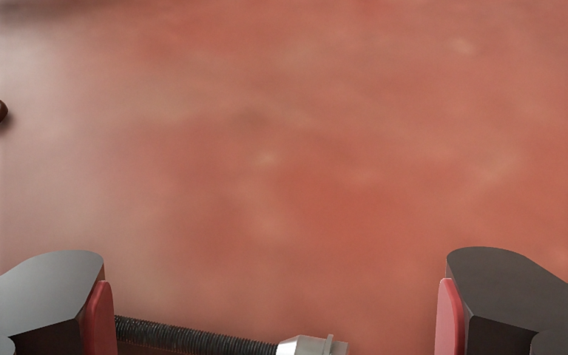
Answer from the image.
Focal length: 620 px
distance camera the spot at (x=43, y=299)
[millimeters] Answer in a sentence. The depth of the spot at (x=43, y=299) is 163 millimeters.
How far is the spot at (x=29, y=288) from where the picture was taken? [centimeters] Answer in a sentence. The z-distance from the camera to the spot at (x=29, y=288) is 16.9 centimeters.
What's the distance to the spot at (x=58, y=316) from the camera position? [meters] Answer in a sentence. The spot at (x=58, y=316) lies at roughly 0.153 meters from the camera.
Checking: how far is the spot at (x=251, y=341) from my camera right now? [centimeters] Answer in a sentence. The camera sees the spot at (x=251, y=341) at a depth of 19.8 centimeters.
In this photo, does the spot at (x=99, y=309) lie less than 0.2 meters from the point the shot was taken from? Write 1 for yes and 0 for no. 1
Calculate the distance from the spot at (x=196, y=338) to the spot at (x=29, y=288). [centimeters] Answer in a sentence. The segment joining the spot at (x=196, y=338) and the spot at (x=29, y=288) has a length of 5.6 centimeters.
